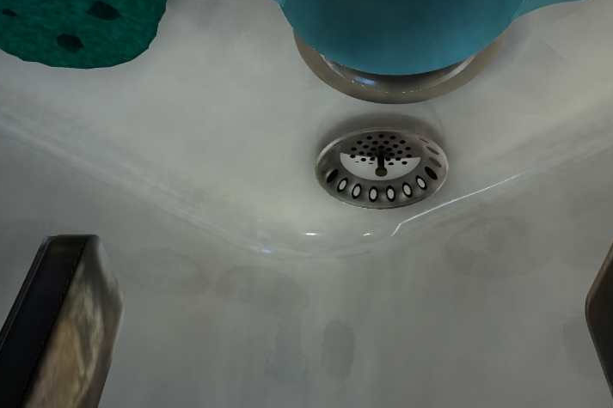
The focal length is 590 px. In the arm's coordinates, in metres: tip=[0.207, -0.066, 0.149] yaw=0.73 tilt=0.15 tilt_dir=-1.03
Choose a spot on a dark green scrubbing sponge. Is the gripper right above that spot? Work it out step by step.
Dark green scrubbing sponge: at (88, 1)
Going straight down, the gripper lands: above the image
Offset right in the image ~ -0.115 m
Offset up in the image ~ -0.069 m
Image right, in the arm's axes = (cos(yaw), sin(yaw)) = (cos(0.73), sin(0.73)) = (0.745, 0.667)
Image up, in the arm's axes = (-sin(yaw), cos(yaw)) = (-0.667, 0.745)
Move = offset right * image right + offset up * image up = -0.115 * (0.745, 0.667) + (-0.069) * (-0.667, 0.745) = (-0.040, -0.128) m
New position = tip + move = (0.207, -0.066) + (-0.040, -0.128) = (0.167, -0.194) m
Length of the move = sqrt((-0.040)**2 + (-0.128)**2) = 0.134 m
Lined up (within 0.02 m)? 0.134 >= 0.02, so no
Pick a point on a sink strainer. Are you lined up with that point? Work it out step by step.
Sink strainer: at (402, 197)
Going straight down, the gripper lands: above the image
Offset right in the image ~ 0.041 m
Offset up in the image ~ -0.256 m
Image right, in the arm's axes = (cos(yaw), sin(yaw)) = (cos(0.73), sin(0.73)) = (0.745, 0.667)
Image up, in the arm's axes = (-sin(yaw), cos(yaw)) = (-0.667, 0.745)
Move = offset right * image right + offset up * image up = 0.041 * (0.745, 0.667) + (-0.256) * (-0.667, 0.745) = (0.201, -0.163) m
New position = tip + move = (0.207, -0.066) + (0.201, -0.163) = (0.408, -0.229) m
Length of the move = sqrt(0.201**2 + (-0.163)**2) = 0.259 m
Lined up (within 0.02 m)? 0.259 >= 0.02, so no
